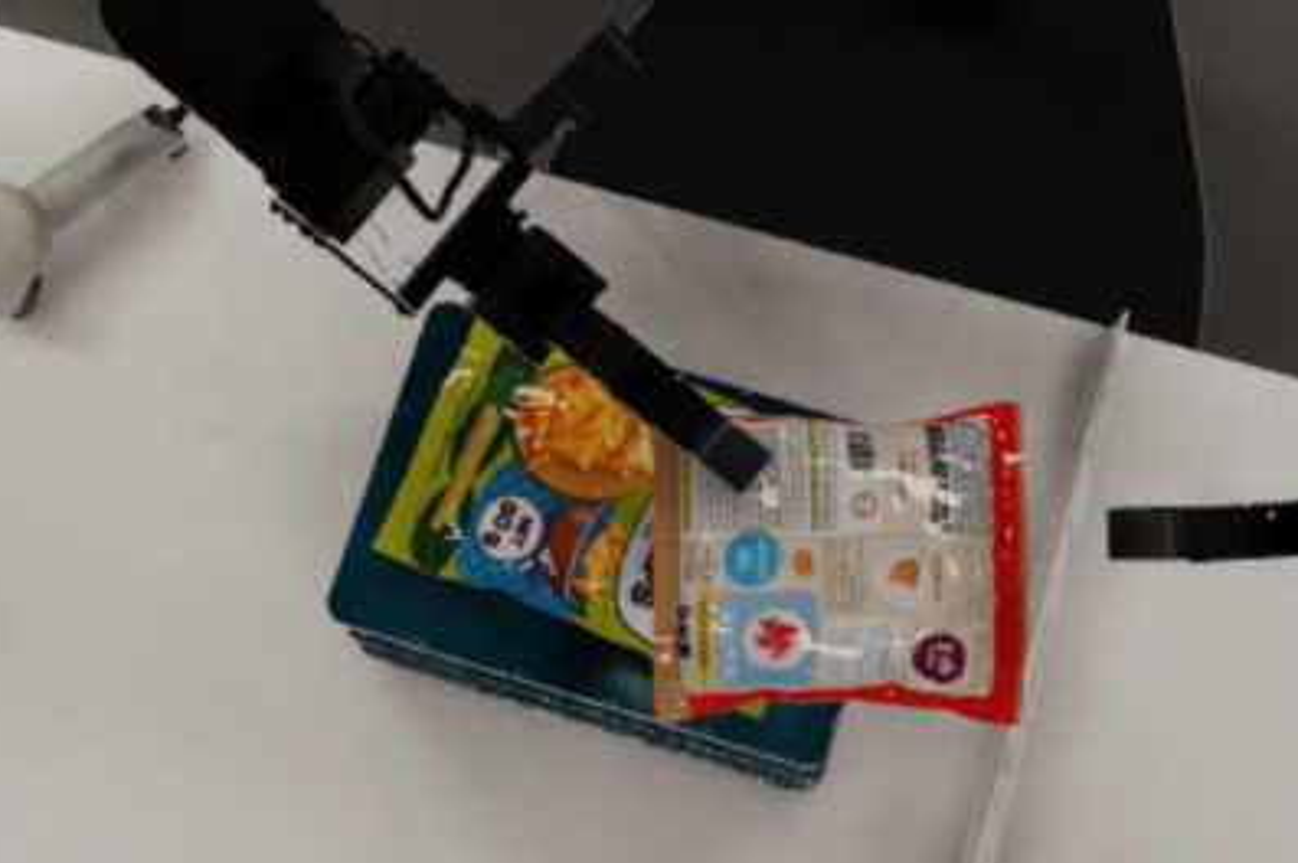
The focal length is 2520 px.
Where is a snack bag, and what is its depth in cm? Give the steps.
Pixel: (900, 524)
Edges: (654, 568), (1026, 563)
Apparent span = sqrt((1026 - 654)^2 + (568 - 563)^2) = 372 px
Physical span ≈ 19.5 cm
Depth = focal length * physical span / apparent span = 2520 * 19.5 / 372 = 132.1 cm
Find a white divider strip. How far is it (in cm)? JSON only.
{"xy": [1044, 626], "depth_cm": 158.3}
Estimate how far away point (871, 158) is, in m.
2.146
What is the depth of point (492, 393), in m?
1.423
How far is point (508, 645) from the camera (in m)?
1.442
